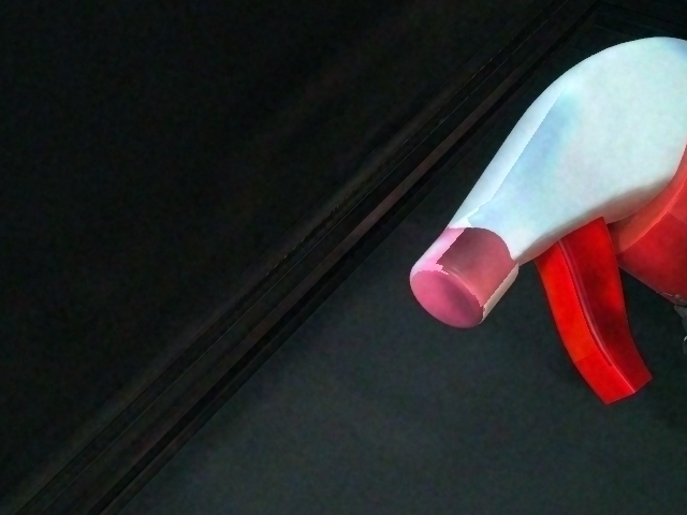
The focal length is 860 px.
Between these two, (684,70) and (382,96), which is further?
(382,96)

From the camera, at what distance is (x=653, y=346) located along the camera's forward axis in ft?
0.899

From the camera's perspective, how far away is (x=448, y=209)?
0.324 metres

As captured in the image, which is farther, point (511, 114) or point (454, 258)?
point (511, 114)

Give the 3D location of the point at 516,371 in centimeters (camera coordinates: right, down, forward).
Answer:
(5.5, 3.6, 27.3)

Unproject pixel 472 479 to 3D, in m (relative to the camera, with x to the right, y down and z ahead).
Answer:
(0.037, 0.064, 0.250)

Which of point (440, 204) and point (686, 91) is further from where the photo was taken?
point (440, 204)

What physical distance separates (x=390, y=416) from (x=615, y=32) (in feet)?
0.727

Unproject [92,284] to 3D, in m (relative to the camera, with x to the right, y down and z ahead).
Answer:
(-0.071, 0.008, 0.242)

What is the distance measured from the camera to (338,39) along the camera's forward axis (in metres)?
0.286

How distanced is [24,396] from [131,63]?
0.318 ft

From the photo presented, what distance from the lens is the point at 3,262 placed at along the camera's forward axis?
213 millimetres

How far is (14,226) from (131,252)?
4.3cm

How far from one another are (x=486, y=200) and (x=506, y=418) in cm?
11.8

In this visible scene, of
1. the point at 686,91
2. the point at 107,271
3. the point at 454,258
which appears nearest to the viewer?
the point at 454,258

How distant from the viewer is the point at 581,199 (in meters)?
0.168

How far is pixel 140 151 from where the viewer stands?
235mm

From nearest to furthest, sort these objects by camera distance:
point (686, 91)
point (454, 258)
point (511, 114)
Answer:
point (454, 258)
point (686, 91)
point (511, 114)

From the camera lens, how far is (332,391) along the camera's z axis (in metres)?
0.275

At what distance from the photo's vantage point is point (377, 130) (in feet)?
1.117

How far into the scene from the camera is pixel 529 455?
253 millimetres

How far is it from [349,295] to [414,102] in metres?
0.098

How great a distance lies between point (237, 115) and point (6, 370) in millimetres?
99
